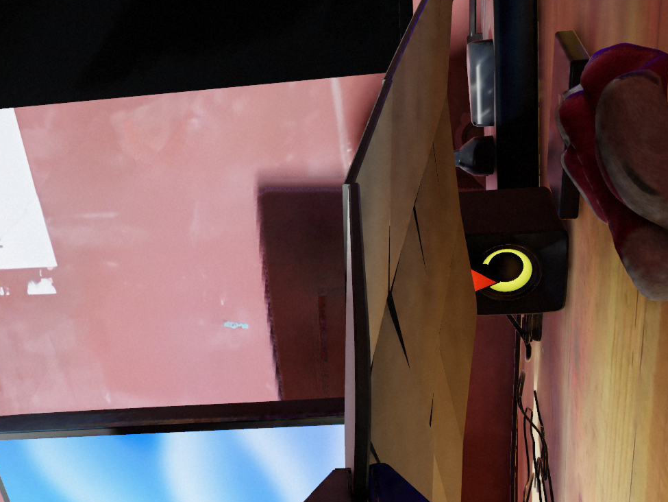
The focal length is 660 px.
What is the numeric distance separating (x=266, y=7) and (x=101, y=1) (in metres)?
0.121

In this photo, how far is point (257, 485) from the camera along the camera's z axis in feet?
1.766

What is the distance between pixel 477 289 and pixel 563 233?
66 mm

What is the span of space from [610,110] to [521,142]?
347mm

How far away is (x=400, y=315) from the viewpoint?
0.722ft

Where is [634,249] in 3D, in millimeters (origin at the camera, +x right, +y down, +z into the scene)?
(94, 0, 207)

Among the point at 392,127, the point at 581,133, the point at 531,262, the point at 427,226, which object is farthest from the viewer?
the point at 531,262

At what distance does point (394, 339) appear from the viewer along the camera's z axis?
0.705 ft

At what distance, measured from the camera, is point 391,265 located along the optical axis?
0.208 m

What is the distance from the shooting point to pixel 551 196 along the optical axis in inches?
18.35

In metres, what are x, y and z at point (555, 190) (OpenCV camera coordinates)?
(0.134, -0.036, 0.402)

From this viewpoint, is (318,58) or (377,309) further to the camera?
(318,58)

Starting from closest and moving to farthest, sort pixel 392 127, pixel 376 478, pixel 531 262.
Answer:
pixel 376 478, pixel 392 127, pixel 531 262

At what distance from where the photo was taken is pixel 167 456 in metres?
0.528

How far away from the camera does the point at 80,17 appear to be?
0.485 meters

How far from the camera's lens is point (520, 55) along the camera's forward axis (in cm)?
52.2

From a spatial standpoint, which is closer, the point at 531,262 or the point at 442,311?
the point at 442,311

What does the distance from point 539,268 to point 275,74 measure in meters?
0.235

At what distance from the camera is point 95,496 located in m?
0.549

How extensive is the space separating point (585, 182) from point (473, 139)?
11.23 inches

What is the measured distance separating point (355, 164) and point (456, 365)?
217 mm

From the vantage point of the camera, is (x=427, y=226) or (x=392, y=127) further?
(x=427, y=226)

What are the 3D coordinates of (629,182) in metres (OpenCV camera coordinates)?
(0.087, -0.020, 0.196)
